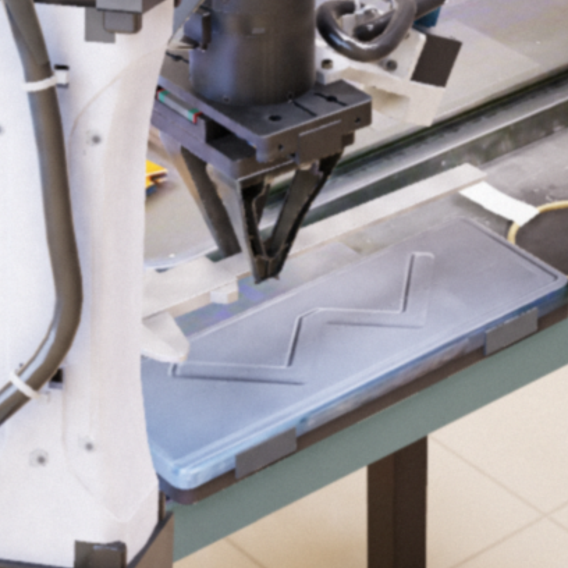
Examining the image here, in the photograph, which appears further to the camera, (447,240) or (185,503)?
(447,240)

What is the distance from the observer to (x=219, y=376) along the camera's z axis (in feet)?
3.734

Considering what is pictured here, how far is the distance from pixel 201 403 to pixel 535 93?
0.352m

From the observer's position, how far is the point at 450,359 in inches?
45.78

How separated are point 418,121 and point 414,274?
108mm

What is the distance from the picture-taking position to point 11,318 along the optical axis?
78.6cm

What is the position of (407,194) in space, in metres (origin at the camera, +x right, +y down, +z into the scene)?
(0.061, -0.045, 1.175)

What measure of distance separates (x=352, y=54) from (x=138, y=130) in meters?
0.287

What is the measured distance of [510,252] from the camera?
1.225 metres

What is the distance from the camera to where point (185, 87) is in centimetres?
106.6

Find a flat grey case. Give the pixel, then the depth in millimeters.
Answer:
(371, 358), 1148 millimeters

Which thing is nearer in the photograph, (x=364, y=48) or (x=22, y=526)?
(x=22, y=526)

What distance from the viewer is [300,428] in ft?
3.652

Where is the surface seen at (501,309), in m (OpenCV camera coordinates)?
(0.109, 0.013, 1.181)

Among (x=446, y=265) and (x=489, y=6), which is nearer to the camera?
(x=446, y=265)

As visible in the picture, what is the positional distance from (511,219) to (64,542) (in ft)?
1.747

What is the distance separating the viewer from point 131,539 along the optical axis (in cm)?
81.3

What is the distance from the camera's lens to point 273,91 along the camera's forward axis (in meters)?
1.048
